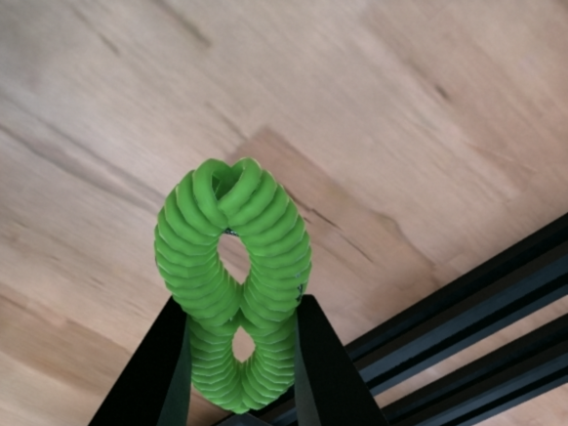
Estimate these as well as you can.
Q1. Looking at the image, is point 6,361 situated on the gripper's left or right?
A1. left

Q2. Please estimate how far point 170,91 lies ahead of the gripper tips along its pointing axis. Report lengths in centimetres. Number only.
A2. 10.0

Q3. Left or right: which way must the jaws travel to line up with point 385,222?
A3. right

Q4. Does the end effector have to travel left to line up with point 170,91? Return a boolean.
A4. True

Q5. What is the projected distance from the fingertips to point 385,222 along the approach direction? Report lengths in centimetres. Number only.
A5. 9.8

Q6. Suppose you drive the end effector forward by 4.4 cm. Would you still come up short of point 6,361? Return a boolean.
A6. True

